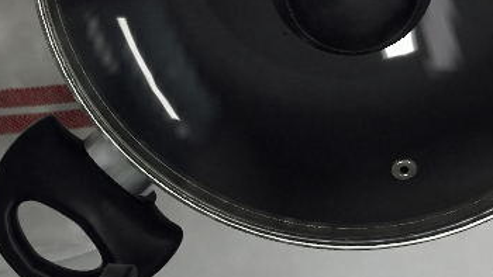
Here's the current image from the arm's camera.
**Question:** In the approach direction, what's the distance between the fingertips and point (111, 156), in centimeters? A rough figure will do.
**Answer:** 17 cm

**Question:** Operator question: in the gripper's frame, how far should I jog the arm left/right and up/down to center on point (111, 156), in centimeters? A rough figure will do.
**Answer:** 9 cm left, 5 cm down

